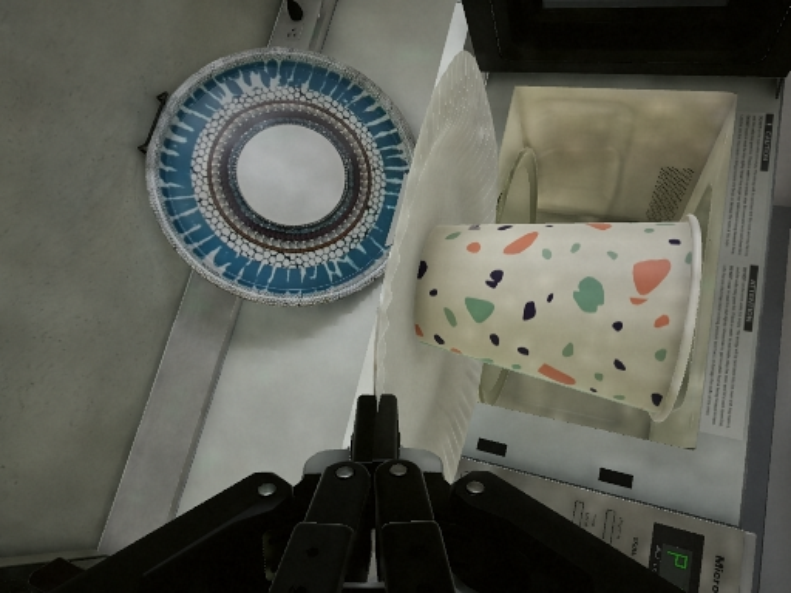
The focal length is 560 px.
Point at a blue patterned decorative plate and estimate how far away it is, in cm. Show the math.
Position in the image: (226, 162)
Edges: (244, 299), (305, 49)
Size in the image = sqrt((305 - 244)^2 + (299 - 49)^2) = 257 px
Real size: about 42.9 cm
Depth = focal length * real size / size in the image = 560 * 42.9 / 257 = 93.5 cm
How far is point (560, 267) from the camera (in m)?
0.225
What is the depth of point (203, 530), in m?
0.116
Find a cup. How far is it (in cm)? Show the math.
Position in the image: (564, 312)
Edges: (414, 318), (694, 318)
Size in the image = 694 - 414 = 280 px
Real size: about 11.1 cm
Depth = focal length * real size / size in the image = 560 * 11.1 / 280 = 22.2 cm
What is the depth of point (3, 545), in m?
0.731
